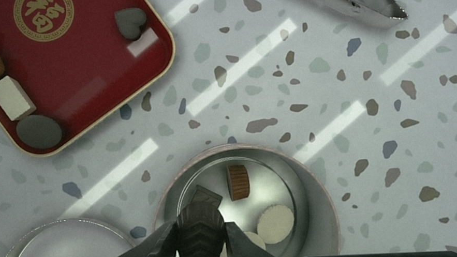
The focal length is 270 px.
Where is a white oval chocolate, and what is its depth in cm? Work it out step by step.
Location: (281, 223)
Opposite edges: (268, 243), (281, 204)
Apparent size = sqrt((281 - 268)**2 + (243 - 204)**2) = 41 px
Physical size ~ 3.5 cm
Depth = focal length * physical size / apparent size = 270 * 3.5 / 41 = 23.0 cm
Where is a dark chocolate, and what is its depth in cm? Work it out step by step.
Location: (37, 138)
Opposite edges: (17, 124), (63, 140)
Apparent size = sqrt((63 - 17)**2 + (140 - 124)**2) = 49 px
Physical size ~ 4.1 cm
Depth = focal length * physical size / apparent size = 270 * 4.1 / 49 = 22.6 cm
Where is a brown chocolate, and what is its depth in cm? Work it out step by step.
Location: (234, 176)
Opposite edges: (235, 164), (240, 199)
Apparent size = sqrt((240 - 235)**2 + (199 - 164)**2) = 35 px
Physical size ~ 3.0 cm
Depth = focal length * physical size / apparent size = 270 * 3.0 / 35 = 23.1 cm
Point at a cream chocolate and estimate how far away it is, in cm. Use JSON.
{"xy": [6, 94], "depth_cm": 24.0}
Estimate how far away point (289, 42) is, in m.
0.257
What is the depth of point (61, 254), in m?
0.254
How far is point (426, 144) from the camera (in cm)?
25.7
